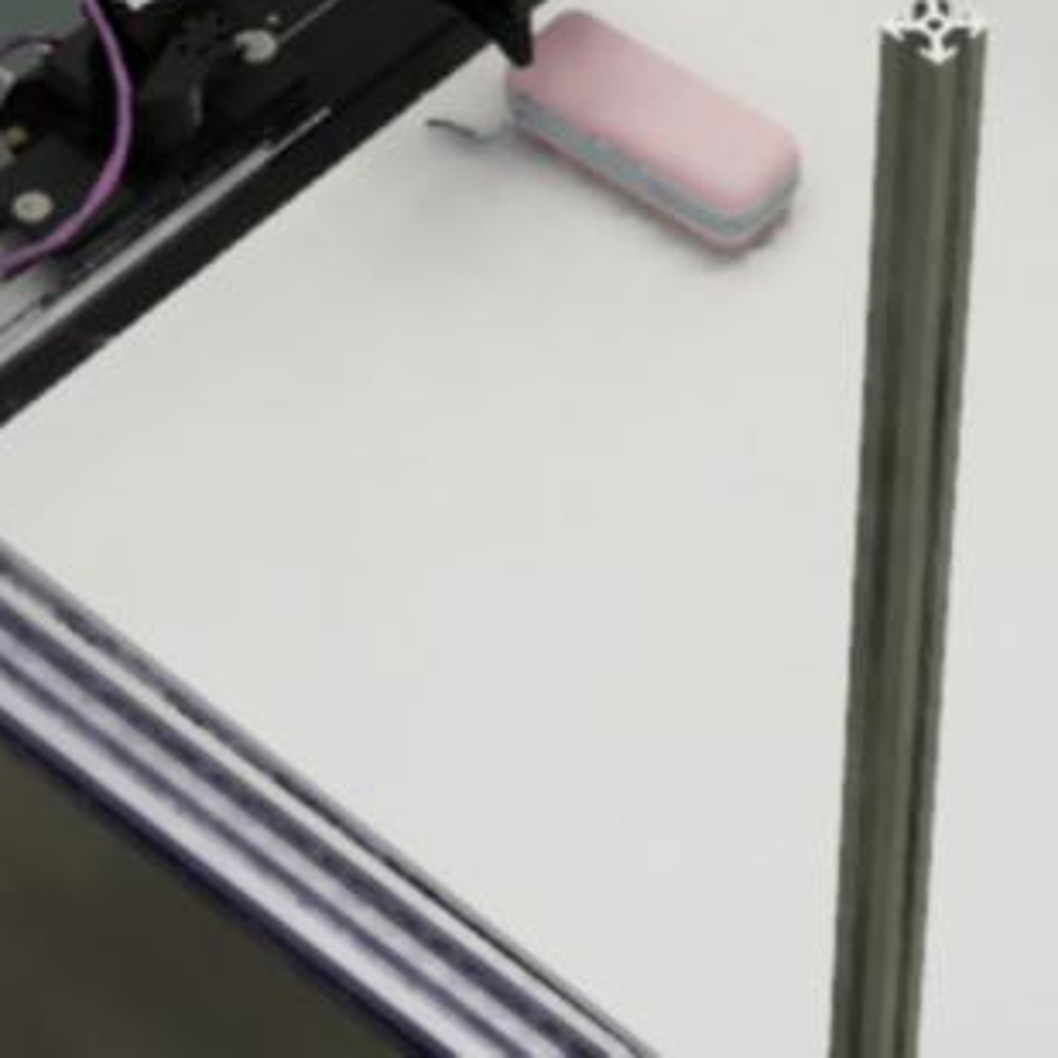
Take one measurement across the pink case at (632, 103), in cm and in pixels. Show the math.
Physical span ≈ 7.6 cm
Endpoints: (604, 174), (653, 52)
Span in pixels = √((653 − 604)² + (174 − 52)²) = 131 px
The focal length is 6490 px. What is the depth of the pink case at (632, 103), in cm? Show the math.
Distance from the camera = focal length × physical span / span in pixels = 6490 × 7.6 / 131 = 376.5 cm
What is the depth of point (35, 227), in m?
3.635
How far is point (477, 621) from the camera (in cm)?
347.6
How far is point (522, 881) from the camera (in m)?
3.355
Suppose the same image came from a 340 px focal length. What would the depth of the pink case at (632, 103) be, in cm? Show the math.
Distance from the camera = focal length × physical span / span in pixels = 340 × 7.6 / 131 = 19.7 cm
